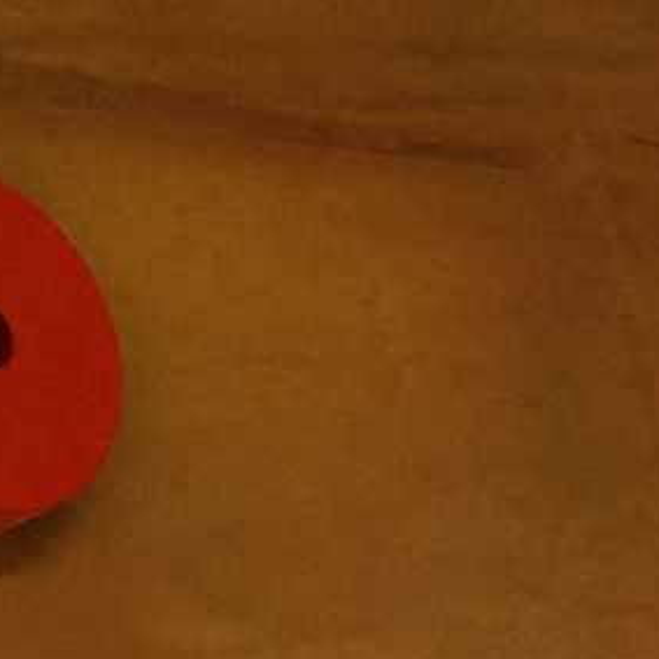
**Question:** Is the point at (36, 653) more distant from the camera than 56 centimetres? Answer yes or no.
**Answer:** no

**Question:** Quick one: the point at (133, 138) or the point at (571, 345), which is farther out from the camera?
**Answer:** point at (571, 345)

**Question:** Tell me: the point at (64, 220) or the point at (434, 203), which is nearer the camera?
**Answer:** point at (64, 220)

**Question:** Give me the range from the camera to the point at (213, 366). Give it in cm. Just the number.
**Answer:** 30.0

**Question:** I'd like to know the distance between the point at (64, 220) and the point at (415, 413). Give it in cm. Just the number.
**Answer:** 5.6

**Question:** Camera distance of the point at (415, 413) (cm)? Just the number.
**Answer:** 32.3

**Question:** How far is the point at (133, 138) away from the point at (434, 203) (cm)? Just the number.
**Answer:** 5.2

